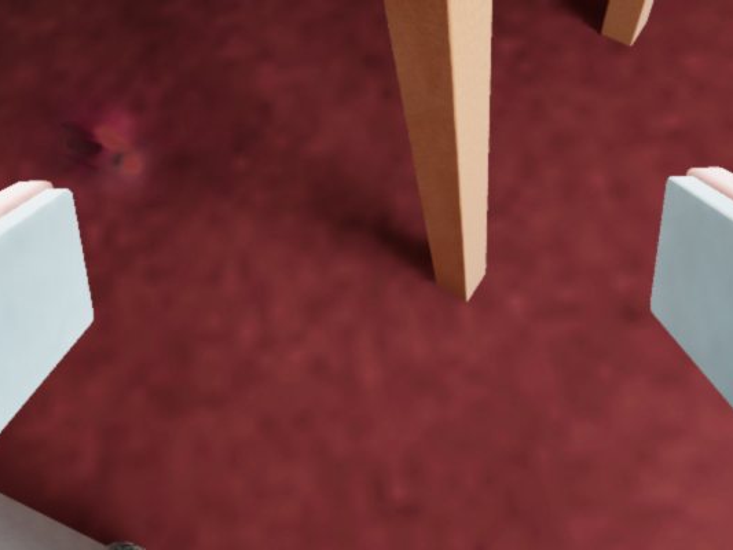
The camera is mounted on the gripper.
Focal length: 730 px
How far is point [435, 491] from where the picture was taken?
[1] 48.6 inches
[2] 32.9 inches
[3] 72.0 inches
2

Point [480, 263] is how far from the camera?
[1] 15.4 inches
[2] 7.2 inches
[3] 3.4 inches
[4] 33.0 inches
4

By how much does the camera's distance to point [216, 299] exceed its distance to point [693, 301]?
[1] 7.4 inches
[2] 72.5 inches
[3] 33.9 inches
[4] 15.8 inches
3

camera to point [594, 524] distance pls
[1] 17.1 inches
[2] 31.5 inches
2

Depth reading at point [72, 179]?
[1] 40.9 inches
[2] 23.6 inches
1

Is point [321, 61] less than 20 inches away from where the picture was taken?
[1] No
[2] Yes
1

How far are point [321, 61] and point [594, 524] from each other?
[1] 50.7 inches
[2] 27.6 inches
[3] 171.8 inches
[4] 93.4 inches
2

